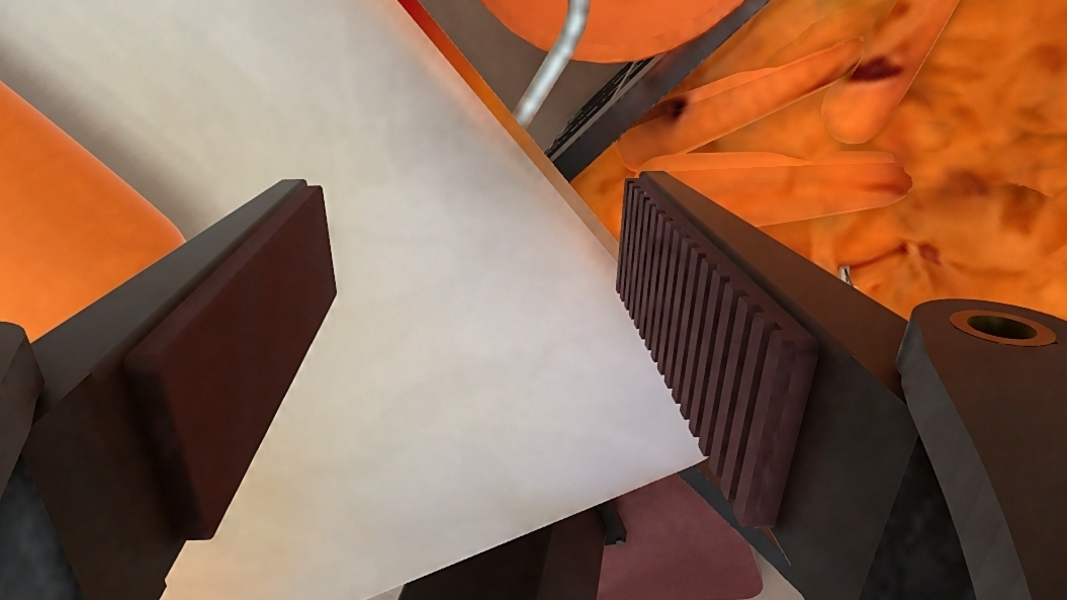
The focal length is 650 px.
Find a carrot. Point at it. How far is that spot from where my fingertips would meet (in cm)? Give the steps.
Where the fingertips would meet: pixel (475, 235), depth ~ 12.3 cm
Carrot: pixel (740, 106), depth ~ 33.2 cm
Forward = object depth - fingertip depth = 33.2 - 12.3 = 20.9 cm
Right of the fingertips ~ 13.3 cm
Down from the fingertips ~ -11.2 cm
Straight-line distance = sqrt(forward**2 + right**2 + down**2) = sqrt(20.9**2 + 13.3**2 + (-11.2)**2) = 27.2 cm
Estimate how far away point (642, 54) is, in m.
0.233
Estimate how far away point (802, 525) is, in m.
0.060
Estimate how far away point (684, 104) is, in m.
0.340
